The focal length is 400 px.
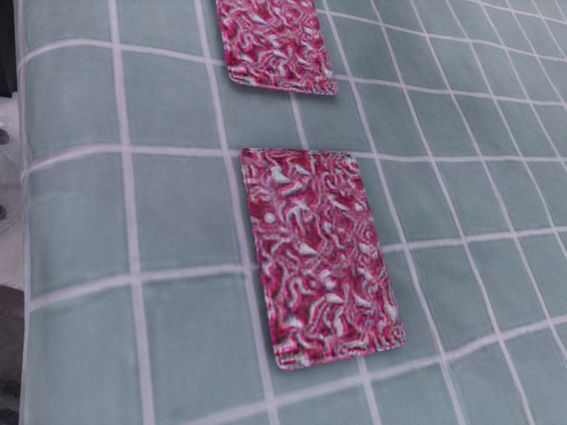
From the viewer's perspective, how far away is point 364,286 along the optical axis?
6.32 inches

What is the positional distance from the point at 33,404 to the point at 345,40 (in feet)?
0.703

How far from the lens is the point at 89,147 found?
0.140 metres

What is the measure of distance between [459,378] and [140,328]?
0.128 m

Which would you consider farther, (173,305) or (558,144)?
(558,144)

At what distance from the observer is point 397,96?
224mm

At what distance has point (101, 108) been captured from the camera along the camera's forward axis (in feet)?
0.480

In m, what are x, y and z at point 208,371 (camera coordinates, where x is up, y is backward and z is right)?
(-0.051, -0.128, -0.024)

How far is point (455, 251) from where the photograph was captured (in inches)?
7.57

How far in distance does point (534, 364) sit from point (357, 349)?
9.7 cm

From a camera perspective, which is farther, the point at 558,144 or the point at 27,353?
the point at 558,144

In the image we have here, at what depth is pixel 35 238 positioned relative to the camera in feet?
0.433

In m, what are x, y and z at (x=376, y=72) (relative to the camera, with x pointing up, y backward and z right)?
(0.078, -0.223, 0.052)

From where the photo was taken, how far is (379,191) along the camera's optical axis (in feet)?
0.617

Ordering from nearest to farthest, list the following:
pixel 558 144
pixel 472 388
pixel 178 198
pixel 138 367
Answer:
pixel 138 367
pixel 178 198
pixel 472 388
pixel 558 144

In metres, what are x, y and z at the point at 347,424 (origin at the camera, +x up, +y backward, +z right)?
(-0.074, -0.139, 0.022)

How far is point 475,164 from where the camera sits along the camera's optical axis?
226 millimetres

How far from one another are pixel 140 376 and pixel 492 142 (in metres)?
0.227

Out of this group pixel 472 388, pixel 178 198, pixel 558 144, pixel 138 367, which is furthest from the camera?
pixel 558 144

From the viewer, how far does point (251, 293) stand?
5.68 inches

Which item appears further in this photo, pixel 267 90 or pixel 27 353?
pixel 267 90

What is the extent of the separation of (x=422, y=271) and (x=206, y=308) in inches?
3.88

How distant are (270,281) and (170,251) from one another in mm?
37
